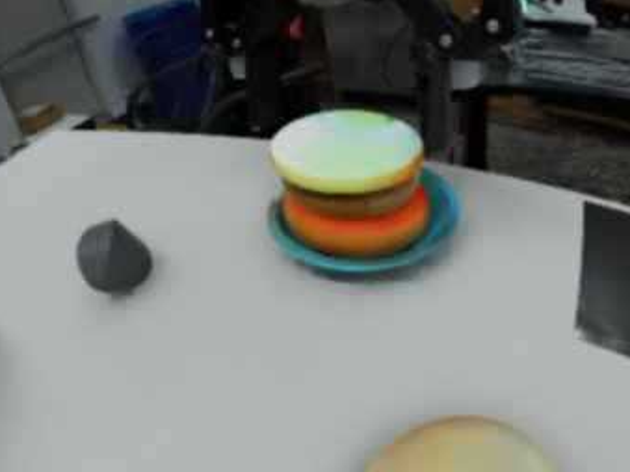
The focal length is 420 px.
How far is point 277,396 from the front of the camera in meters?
0.144

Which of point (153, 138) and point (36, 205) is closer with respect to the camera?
point (36, 205)

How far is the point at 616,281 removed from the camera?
16.1cm

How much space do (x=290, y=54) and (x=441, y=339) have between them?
0.977 m

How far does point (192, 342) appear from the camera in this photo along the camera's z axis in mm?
169

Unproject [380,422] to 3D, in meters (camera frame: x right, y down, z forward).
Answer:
(0.023, 0.062, 0.130)

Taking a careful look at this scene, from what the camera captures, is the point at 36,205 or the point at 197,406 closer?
the point at 197,406

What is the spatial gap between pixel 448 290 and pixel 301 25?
3.063 feet

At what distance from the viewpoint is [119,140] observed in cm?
39.3

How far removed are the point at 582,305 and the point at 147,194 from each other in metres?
0.275

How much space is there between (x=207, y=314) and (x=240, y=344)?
26 millimetres

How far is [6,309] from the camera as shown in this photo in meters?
0.203

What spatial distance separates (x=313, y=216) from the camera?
187 mm

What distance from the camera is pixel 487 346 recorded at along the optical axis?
0.148 meters

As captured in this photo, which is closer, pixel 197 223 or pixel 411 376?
pixel 411 376

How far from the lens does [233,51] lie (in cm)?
18.8

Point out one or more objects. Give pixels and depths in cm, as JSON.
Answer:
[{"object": "round flattened disc", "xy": [346, 153], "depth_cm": 17.8}]

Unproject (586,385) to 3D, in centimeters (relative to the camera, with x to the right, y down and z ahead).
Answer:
(10.1, 5.2, 12.6)
